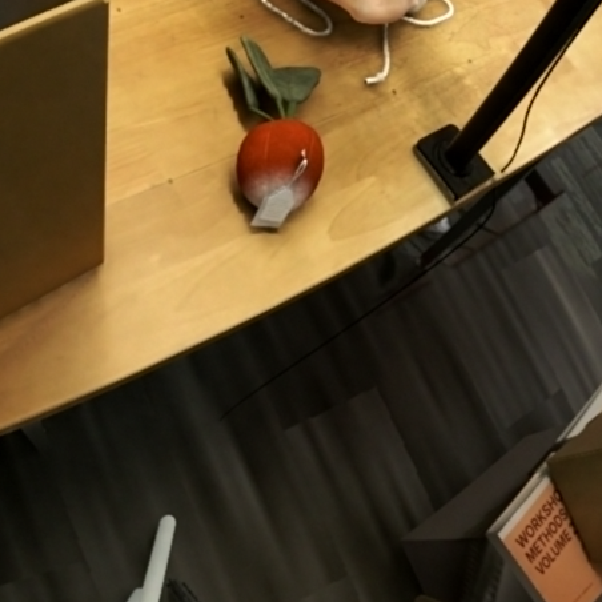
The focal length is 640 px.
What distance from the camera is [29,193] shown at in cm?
35.3

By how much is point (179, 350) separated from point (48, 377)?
0.111 m

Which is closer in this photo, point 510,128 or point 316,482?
point 510,128

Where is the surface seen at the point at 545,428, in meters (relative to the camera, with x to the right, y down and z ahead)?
(0.656, 0.357, 1.618)

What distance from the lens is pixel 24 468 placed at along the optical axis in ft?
4.047

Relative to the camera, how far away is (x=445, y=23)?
0.770 metres

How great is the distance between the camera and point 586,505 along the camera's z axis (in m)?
0.894

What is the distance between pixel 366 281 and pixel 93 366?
3.808ft

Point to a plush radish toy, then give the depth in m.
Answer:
(275, 159), 0.540 m

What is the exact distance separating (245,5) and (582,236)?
1533 mm

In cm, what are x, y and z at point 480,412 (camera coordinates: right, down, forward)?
(45.9, 29.2, 158.0)

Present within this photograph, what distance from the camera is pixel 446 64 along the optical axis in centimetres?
74.0

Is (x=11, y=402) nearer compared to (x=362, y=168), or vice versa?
(x=11, y=402)

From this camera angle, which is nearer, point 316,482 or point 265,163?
point 265,163

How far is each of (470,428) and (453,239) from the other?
1.544 ft

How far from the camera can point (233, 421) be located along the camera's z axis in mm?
1402

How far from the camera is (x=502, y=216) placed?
1810 mm

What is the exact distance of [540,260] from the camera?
1.795 meters
